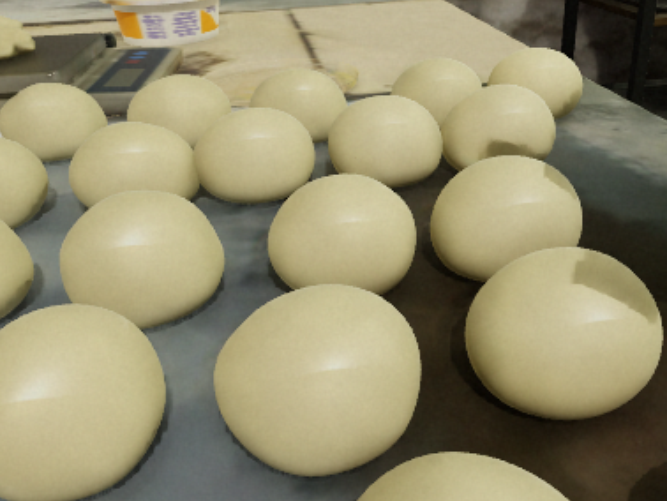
* **larger camera distance the point at (387, 203) or the point at (103, 441):** the point at (387, 203)
* **the dough ball @ (314, 410) camera range:** 18.1cm
* **more remote of the point at (16, 163) and the point at (334, 471):** the point at (16, 163)
* **the point at (553, 471) depth:** 18.9cm
